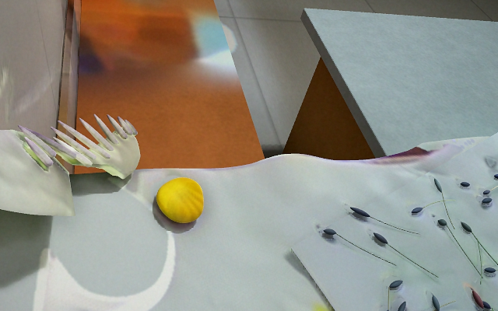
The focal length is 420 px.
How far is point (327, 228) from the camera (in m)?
0.246
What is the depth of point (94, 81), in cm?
82.4
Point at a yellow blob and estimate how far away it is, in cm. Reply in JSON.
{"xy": [188, 201], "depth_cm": 22.4}
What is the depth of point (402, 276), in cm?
23.6
